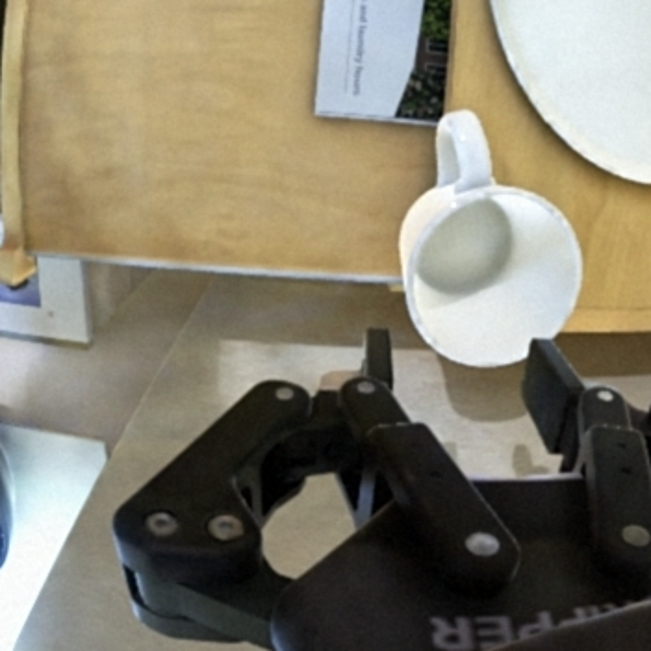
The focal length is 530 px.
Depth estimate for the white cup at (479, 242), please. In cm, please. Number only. 33.4
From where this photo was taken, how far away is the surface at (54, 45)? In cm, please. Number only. 31.8
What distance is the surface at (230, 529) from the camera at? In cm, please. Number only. 7.8
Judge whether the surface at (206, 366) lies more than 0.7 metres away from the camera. No.
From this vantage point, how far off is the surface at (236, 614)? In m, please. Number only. 0.074
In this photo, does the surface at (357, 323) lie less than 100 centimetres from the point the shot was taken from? Yes.
